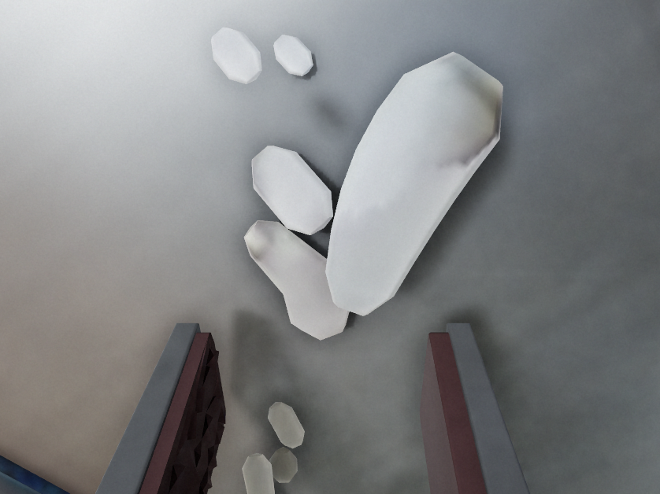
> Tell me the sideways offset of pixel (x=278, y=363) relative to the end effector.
0.4 inches to the left
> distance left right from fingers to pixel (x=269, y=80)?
0.3 inches to the left
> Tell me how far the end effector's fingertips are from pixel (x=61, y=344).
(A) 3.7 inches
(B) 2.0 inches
B
